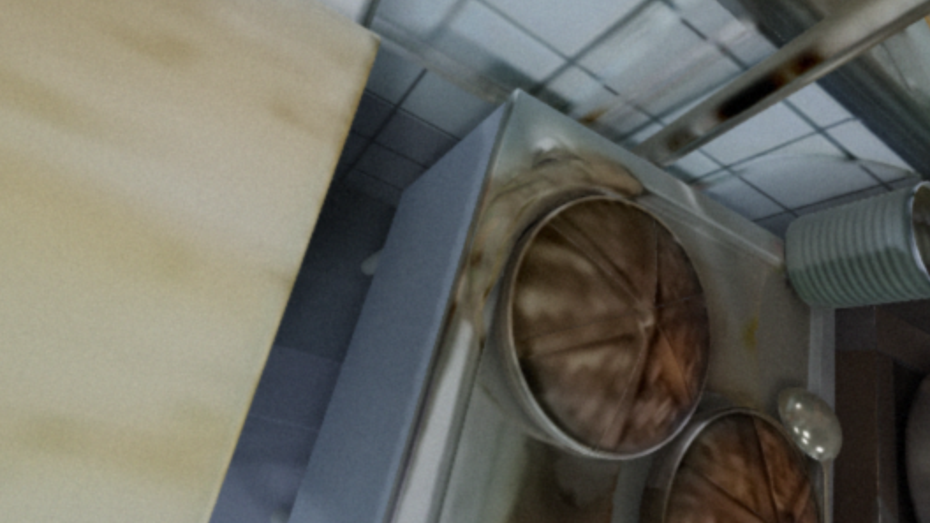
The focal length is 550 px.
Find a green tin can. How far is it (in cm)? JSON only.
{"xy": [863, 242], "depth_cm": 74.1}
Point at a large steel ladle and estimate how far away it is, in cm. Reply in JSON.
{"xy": [816, 435], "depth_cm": 73.8}
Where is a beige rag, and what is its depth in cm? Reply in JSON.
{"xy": [620, 184], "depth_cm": 67.3}
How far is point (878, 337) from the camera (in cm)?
82.8
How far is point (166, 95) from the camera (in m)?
0.37
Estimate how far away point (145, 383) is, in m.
0.33
